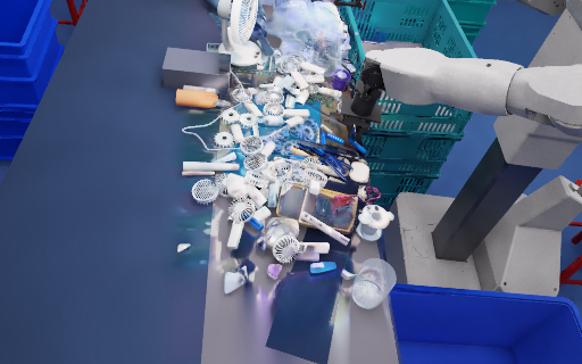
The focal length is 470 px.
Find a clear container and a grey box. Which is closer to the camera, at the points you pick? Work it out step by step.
Clear container: at (366, 294), depth ≈ 97.9 cm
Grey box: at (209, 73), depth ≈ 136.1 cm
Comparison: 97.9 < 136.1
Closer: clear container
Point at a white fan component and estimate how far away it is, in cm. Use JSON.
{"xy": [232, 183], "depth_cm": 115.9}
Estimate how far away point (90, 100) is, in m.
1.32
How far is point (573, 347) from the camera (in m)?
1.24
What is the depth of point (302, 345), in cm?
95.9
